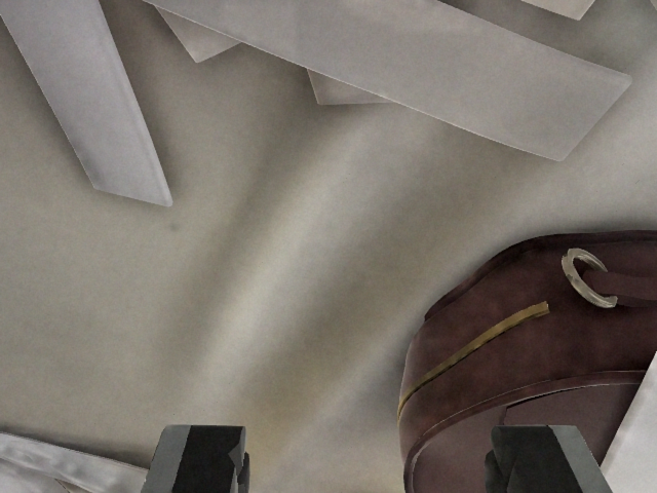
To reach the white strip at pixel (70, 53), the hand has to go left.
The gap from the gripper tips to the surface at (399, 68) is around 3.6 inches.
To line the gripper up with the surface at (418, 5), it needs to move 0.5 inches right.
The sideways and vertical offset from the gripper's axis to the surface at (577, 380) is 2.9 inches right and 1.4 inches down.
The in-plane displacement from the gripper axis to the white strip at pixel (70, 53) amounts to 3.2 inches left and 2.4 inches up.
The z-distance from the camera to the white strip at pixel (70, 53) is 5.7 inches.
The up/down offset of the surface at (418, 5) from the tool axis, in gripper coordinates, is 2.9 inches up.
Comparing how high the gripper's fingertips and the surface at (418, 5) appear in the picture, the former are lower.
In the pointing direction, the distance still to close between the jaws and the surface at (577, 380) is 2.1 inches.
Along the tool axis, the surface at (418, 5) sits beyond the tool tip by 2.5 inches.
